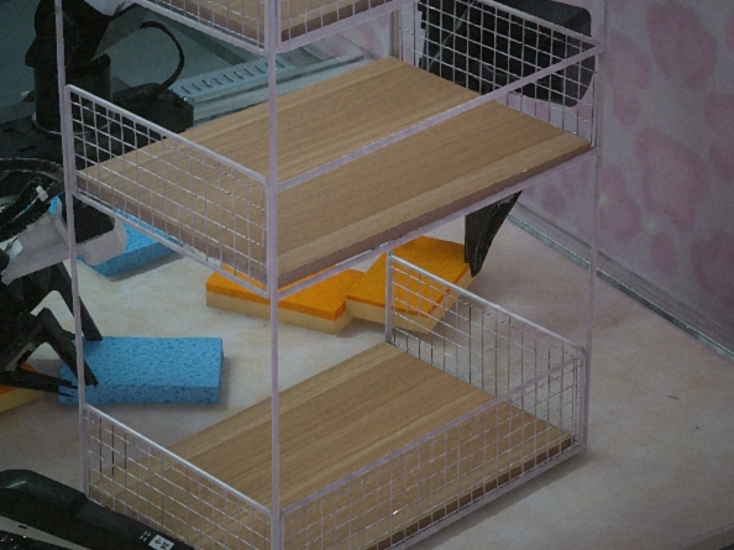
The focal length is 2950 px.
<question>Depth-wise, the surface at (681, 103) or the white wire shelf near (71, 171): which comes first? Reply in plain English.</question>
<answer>Comparing the surface at (681, 103) and the white wire shelf near (71, 171), the smaller distance from the camera belongs to the white wire shelf near (71, 171).</answer>
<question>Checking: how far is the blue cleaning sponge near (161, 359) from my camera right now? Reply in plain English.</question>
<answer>The distance between the lens and the blue cleaning sponge near (161, 359) is 2.17 m.</answer>
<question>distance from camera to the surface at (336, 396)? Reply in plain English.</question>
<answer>In camera coordinates, the surface at (336, 396) has a depth of 2.12 m.</answer>
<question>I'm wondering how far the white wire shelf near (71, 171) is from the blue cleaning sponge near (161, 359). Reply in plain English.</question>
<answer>The actual distance between the blue cleaning sponge near (161, 359) and the white wire shelf near (71, 171) is close to 0.31 m.</answer>
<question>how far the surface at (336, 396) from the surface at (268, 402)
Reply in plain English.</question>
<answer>distance from the surface at (336, 396) to the surface at (268, 402) is roughly 0.05 m</answer>
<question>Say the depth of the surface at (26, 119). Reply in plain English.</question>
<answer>From the look of it, the surface at (26, 119) is 2.50 m from the camera.</answer>
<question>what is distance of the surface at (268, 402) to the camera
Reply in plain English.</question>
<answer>The distance from the camera to the surface at (268, 402) comes out to 2.12 m.</answer>
